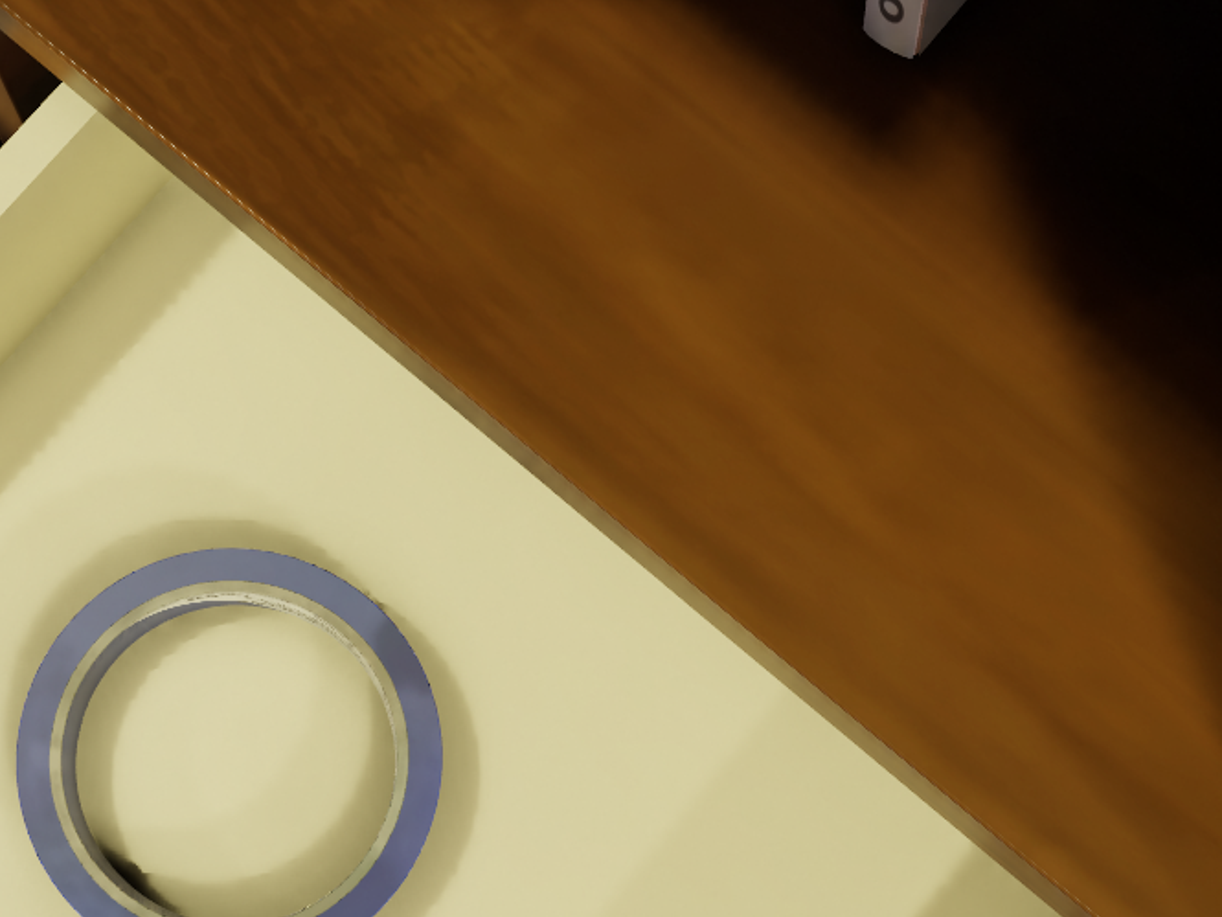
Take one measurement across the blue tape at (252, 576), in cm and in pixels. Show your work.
True size ~ 9.6 cm
Edges: (16, 761), (442, 761)
Size in the image = 442 - 16 = 426 px
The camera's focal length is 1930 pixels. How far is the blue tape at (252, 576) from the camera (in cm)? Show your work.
Depth = focal length * true size / size in the image = 1930 * 9.6 / 426 = 43.5 cm
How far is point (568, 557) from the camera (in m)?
0.468
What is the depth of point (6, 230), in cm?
41.8
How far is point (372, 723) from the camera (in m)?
0.462
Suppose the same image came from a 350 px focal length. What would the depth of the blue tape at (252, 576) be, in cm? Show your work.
Depth = focal length * true size / size in the image = 350 * 9.6 / 426 = 7.9 cm
